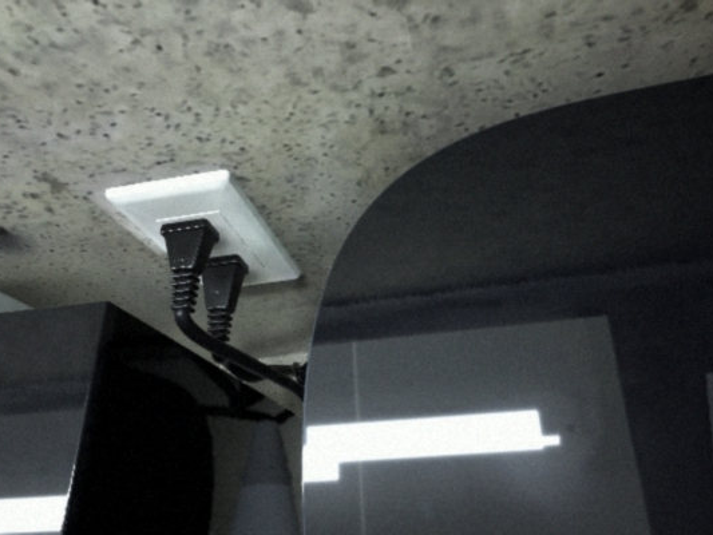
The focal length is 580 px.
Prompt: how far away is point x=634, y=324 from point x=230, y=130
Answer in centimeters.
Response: 16.6 cm

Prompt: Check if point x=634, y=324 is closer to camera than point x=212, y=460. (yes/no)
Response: Yes

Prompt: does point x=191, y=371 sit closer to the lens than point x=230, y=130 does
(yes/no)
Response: No

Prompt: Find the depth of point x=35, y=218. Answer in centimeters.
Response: 29.1 cm

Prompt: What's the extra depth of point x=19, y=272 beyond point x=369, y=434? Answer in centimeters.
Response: 18.1 cm

